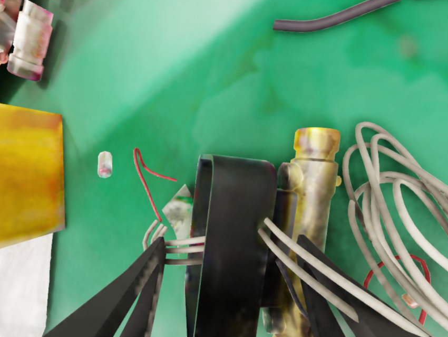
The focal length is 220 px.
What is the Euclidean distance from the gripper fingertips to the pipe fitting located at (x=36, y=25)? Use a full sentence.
The pipe fitting located at (x=36, y=25) is located 34.6 centimeters from the end effector's fingertips.

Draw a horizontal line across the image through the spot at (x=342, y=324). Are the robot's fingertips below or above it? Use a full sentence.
In the image, the robot's fingertips are above the spot at (x=342, y=324).

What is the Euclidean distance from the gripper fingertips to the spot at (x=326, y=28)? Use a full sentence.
The spot at (x=326, y=28) is located 17.6 centimeters from the end effector's fingertips.

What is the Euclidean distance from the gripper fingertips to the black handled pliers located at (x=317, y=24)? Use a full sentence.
The black handled pliers located at (x=317, y=24) is located 17.4 centimeters from the end effector's fingertips.

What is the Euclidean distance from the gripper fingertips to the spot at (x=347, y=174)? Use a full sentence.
The spot at (x=347, y=174) is located 9.1 centimeters from the end effector's fingertips.

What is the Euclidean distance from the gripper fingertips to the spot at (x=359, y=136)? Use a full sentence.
The spot at (x=359, y=136) is located 10.7 centimeters from the end effector's fingertips.

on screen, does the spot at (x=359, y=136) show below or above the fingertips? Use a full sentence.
The spot at (x=359, y=136) appears above the fingertips in the photo.

